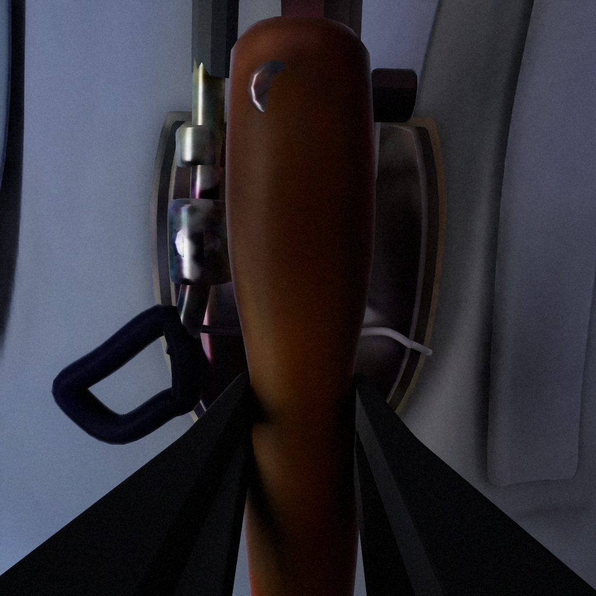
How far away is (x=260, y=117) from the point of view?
0.07 m

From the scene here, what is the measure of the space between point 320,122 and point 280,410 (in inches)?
2.43

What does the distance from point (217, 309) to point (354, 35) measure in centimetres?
11.0

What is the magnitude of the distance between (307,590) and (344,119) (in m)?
0.11

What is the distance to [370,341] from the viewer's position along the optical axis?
16.1 centimetres

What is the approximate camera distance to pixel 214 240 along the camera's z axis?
0.12 meters

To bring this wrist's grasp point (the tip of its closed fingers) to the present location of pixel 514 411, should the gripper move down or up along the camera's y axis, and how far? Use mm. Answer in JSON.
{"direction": "down", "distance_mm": 33}

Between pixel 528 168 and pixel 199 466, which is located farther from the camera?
pixel 528 168

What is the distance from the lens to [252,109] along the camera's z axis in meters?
0.07

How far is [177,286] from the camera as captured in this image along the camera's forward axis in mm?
164

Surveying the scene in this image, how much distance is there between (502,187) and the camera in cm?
18.0

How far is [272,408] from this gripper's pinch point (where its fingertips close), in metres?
0.02

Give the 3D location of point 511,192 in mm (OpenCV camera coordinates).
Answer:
(100, -49, 181)

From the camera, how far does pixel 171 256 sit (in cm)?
12.4

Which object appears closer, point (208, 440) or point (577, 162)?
point (208, 440)

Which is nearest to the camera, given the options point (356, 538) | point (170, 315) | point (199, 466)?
point (199, 466)

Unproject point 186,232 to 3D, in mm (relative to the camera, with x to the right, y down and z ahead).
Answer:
(-35, -20, 119)

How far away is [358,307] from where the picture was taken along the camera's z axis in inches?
3.52

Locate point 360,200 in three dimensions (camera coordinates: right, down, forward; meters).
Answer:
(0.013, -0.020, 0.077)

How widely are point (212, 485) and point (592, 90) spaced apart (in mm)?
222

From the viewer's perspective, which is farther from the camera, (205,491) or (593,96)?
(593,96)

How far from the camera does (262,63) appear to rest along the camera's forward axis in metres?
0.07

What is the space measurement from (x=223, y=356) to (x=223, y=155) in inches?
3.18

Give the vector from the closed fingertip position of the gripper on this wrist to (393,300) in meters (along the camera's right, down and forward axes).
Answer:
(0.038, -0.025, 0.051)

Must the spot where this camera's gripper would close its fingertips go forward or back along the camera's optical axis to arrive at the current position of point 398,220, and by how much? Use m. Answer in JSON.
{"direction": "forward", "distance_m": 0.046}

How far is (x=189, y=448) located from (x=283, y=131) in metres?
0.06

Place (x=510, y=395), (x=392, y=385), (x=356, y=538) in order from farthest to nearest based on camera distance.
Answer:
(x=510, y=395)
(x=392, y=385)
(x=356, y=538)
